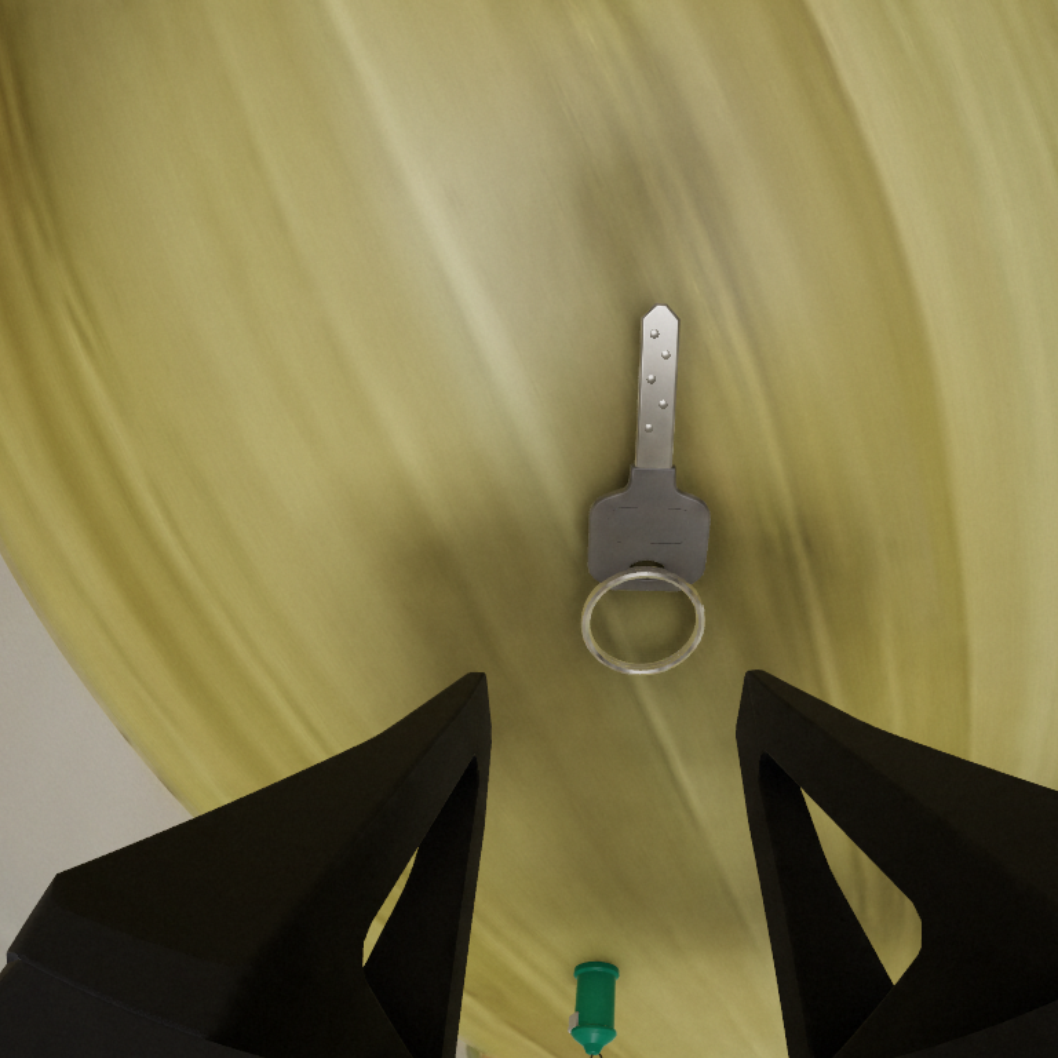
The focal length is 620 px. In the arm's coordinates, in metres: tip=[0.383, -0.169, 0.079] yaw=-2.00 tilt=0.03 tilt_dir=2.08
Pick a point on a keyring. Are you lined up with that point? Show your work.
Keyring: at (621, 517)
Where the gripper would land: (610, 582)
Offset right in the picture ≈ 0.002 m
Offset up in the picture ≈ 0.017 m
Picture right, in the arm's axes = (cos(yaw), sin(yaw)) = (cos(-2.00), sin(-2.00)) = (-0.416, -0.909)
Picture up, in the arm's axes = (-sin(yaw), cos(yaw)) = (0.909, -0.416)
Move = offset right × picture right + offset up × picture up = 0.002 × (-0.416, -0.909) + 0.017 × (0.909, -0.416) = (0.015, -0.009) m
Target = tip + move = (0.383, -0.169) + (0.015, -0.009) = (0.398, -0.178) m
Distance to move = √(0.015² + (-0.009)²) = 0.017 m
Lined up (within 0.02 m)? 0.017 < 0.02, so yes
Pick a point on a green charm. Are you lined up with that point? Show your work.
Green charm: at (599, 1027)
Where the gripper would land: (610, 582)
Offset right in the picture ≈ 0.002 m
Offset up in the picture ≈ -0.177 m
Picture right, in the arm's axes = (cos(yaw), sin(yaw)) = (cos(-2.00), sin(-2.00)) = (-0.416, -0.909)
Picture up, in the arm's axes = (-sin(yaw), cos(yaw)) = (0.909, -0.416)
Move = offset right × picture right + offset up × picture up = 0.002 × (-0.416, -0.909) + (-0.177) × (0.909, -0.416) = (-0.162, 0.072) m
Target = tip + move = (0.383, -0.169) + (-0.162, 0.072) = (0.221, -0.097) m
Distance to move = √((-0.162)² + 0.072²) = 0.177 m
Lined up (within 0.02 m)? 0.177 ≥ 0.02, so no
